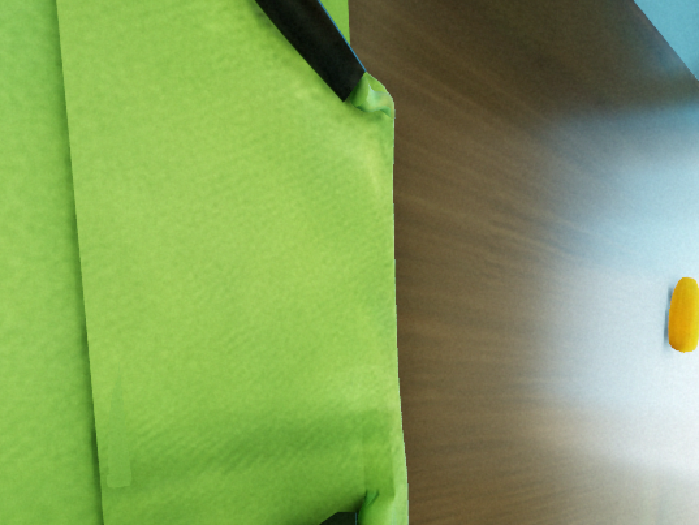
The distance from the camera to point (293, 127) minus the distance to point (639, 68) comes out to -0.149 m.
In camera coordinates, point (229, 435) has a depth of 0.124 m.
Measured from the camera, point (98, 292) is 0.112 m away.
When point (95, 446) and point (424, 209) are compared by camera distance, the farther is point (424, 209).
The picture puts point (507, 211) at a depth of 0.205 m.
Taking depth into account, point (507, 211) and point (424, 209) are 0.047 m apart.
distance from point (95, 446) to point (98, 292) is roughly 0.033 m
